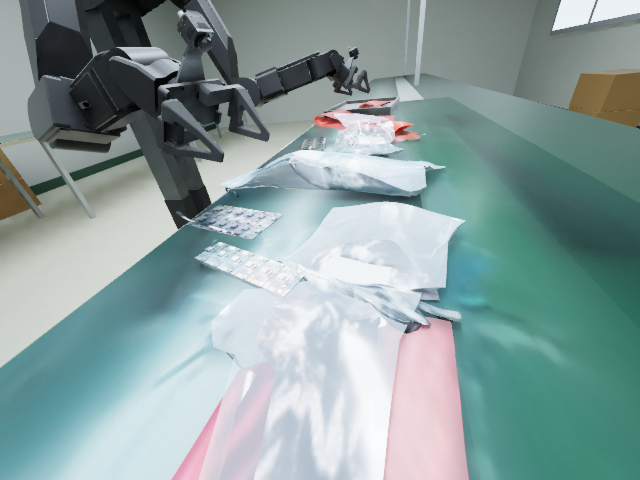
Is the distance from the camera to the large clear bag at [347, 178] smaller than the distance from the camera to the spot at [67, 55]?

yes

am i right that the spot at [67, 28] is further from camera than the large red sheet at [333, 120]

no

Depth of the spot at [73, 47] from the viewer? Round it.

The camera is 51cm from the spot at [73, 47].

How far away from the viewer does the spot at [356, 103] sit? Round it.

Roughly 141cm.

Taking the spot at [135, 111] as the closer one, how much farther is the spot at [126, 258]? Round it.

140cm farther.

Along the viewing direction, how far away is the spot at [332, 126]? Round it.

About 98cm from the camera.

